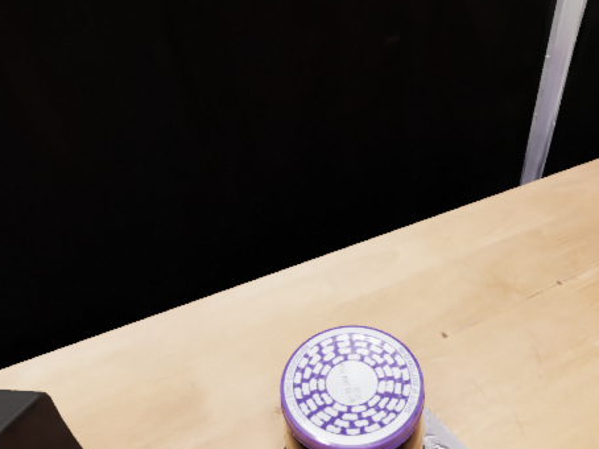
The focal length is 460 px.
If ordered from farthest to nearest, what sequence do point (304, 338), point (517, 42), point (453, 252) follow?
point (517, 42)
point (453, 252)
point (304, 338)

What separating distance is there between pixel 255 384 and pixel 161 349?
0.10 meters

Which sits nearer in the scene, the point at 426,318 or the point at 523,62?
the point at 426,318

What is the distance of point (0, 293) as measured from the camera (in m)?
0.66

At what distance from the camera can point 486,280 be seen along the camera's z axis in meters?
0.43

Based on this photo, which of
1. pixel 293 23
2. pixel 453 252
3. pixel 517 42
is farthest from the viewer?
pixel 517 42

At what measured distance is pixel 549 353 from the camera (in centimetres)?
35.5

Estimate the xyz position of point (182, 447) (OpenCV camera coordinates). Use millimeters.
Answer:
(-83, 161, 332)

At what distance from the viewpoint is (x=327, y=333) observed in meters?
0.23

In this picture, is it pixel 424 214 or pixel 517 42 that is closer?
pixel 517 42

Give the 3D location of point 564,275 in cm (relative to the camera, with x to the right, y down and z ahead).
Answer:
(26.0, 5.0, 42.3)

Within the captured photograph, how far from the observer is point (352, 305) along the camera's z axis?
423mm

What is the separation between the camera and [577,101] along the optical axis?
69.1 cm

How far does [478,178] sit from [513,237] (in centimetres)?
43.1

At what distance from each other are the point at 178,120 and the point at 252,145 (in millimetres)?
153

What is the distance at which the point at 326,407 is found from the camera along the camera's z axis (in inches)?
7.71

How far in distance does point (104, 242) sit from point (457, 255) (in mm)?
470

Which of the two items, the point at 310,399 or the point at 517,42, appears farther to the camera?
the point at 517,42

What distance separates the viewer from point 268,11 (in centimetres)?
60.3

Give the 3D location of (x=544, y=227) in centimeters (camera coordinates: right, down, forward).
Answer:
(27.3, 0.4, 48.4)

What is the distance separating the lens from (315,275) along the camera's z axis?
0.46 meters

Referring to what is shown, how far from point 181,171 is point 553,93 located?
60.1 centimetres

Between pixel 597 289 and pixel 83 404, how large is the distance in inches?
18.04
